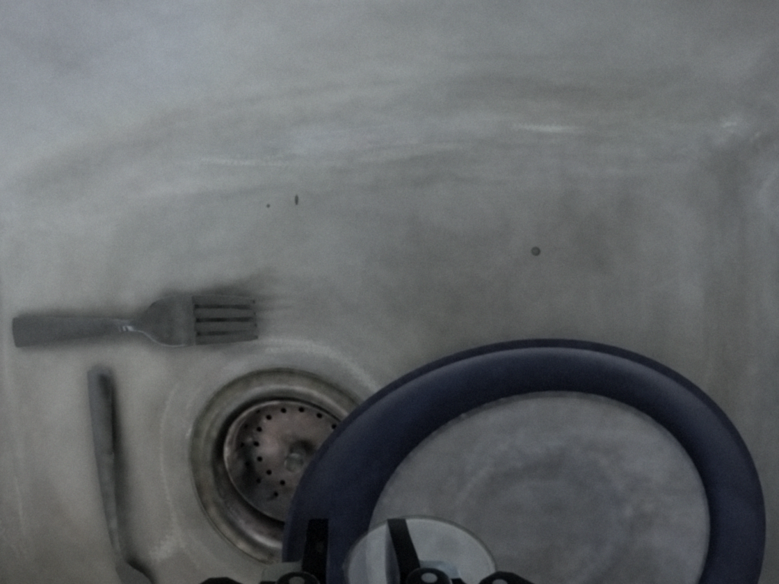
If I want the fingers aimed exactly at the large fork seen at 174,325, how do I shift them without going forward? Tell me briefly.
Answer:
Approximately 9.1 cm to the left and 7.6 cm up.
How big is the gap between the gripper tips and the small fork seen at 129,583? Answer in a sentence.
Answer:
I estimate 19.2 cm.
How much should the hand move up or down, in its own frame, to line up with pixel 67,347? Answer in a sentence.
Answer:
For the arm to point straight at pixel 67,347, its up/down shift in the end effector's frame is 6.1 cm up.
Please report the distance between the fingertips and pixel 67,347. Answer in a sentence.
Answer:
It's 21.2 cm.
